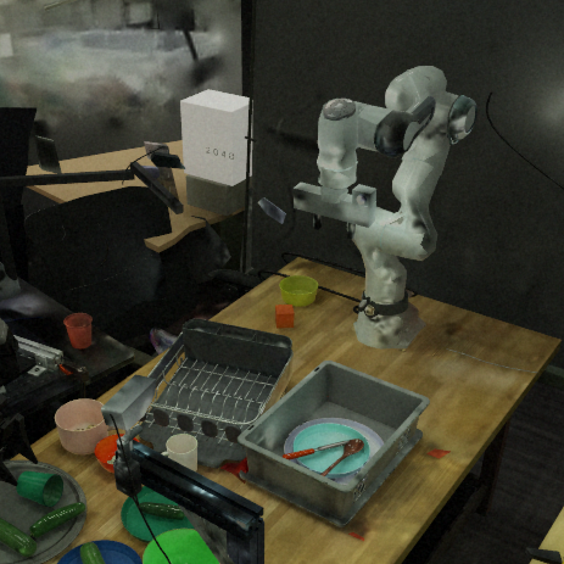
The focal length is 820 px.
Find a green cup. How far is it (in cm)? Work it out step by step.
Location: (43, 486)
Opposite edges: (37, 501), (41, 472)
Size in the image = √((41 - 37)² + (501 - 472)²) = 29 px
True size ≈ 6.5 cm
Distance = focal length · true size / size in the image = 820 · 6.5 / 29 = 183.8 cm
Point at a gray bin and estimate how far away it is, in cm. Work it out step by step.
Location: (301, 484)
Opposite edges: (285, 395), (384, 481)
Size in the image = √((384 - 285)² + (481 - 395)²) = 131 px
True size ≈ 30.7 cm
Distance = focal length · true size / size in the image = 820 · 30.7 / 131 = 192.2 cm
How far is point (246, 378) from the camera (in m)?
2.186
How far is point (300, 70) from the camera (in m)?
2.590
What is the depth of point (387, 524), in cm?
179.2
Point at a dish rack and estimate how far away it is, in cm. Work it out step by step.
Location: (238, 345)
Opposite edges: (182, 337), (288, 358)
Size in the image = √((288 - 182)² + (358 - 337)²) = 108 px
True size ≈ 29.6 cm
Distance = focal length · true size / size in the image = 820 · 29.6 / 108 = 224.7 cm
